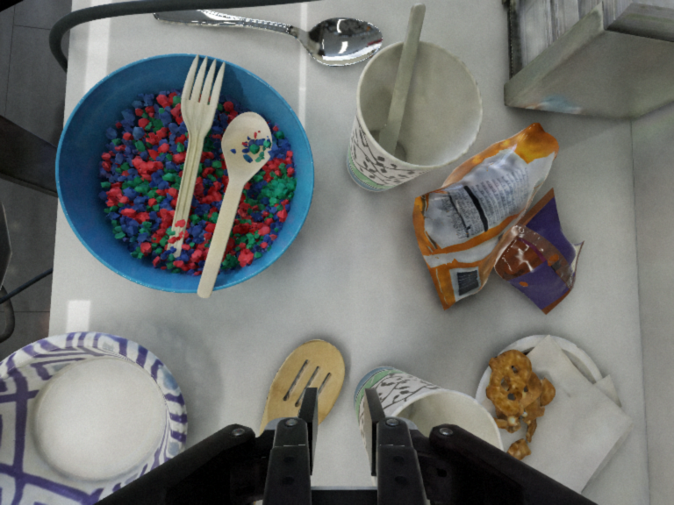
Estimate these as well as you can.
distance from camera to pixel [66, 465]: 26.9cm
camera depth of the metal napkin holder at [635, 86]: 31.7cm
viewer distance to pixel [630, 135]: 38.3cm
how much farther the silver spoon at [362, 40] is than the orange snack bag at [489, 211]: 4.6cm
pixel [370, 445] or the beige utensil at [250, 125] in front: Pixel [370, 445]
farther from viewpoint pixel [324, 177] vs the beige fork at [203, 118]: Pixel [324, 177]
